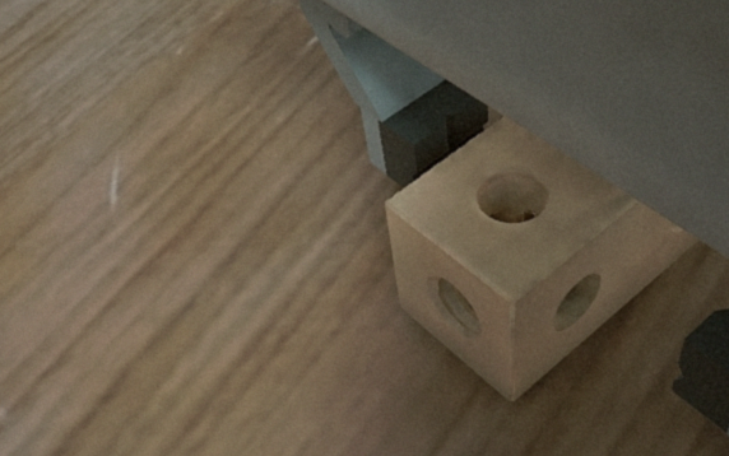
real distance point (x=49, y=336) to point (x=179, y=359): 29 millimetres.
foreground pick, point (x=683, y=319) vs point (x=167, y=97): Point (x=683, y=319).
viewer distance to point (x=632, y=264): 158 millimetres.
